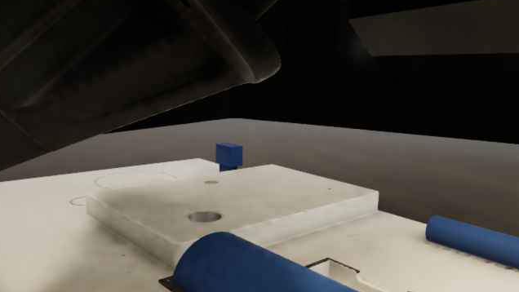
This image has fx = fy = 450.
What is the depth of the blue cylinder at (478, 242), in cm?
21.7
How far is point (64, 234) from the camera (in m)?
0.239
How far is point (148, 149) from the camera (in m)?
0.526
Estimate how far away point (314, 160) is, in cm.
49.7
